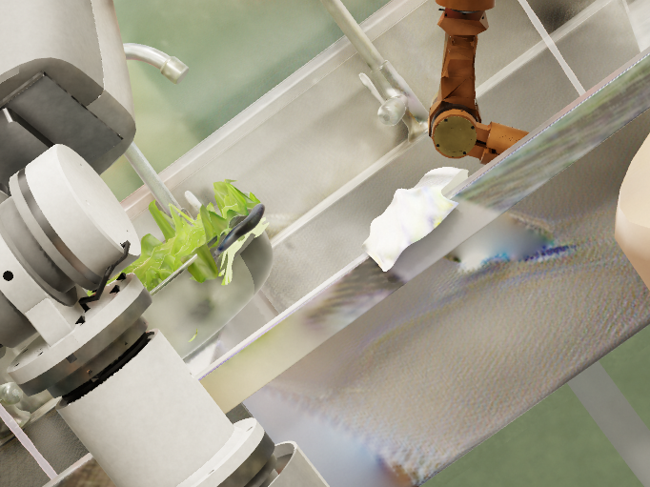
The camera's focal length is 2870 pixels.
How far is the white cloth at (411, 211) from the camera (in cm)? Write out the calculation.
Real size ≈ 11.8 cm
Opposite edges: (369, 255), (456, 167)
Size in the image = sqrt((456 - 369)^2 + (255 - 167)^2) = 124 px
Distance from the camera = focal length * real size / size in the image = 2870 * 11.8 / 124 = 273.1 cm
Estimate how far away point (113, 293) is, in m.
2.198
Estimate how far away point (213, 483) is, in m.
2.179
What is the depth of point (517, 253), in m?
2.749
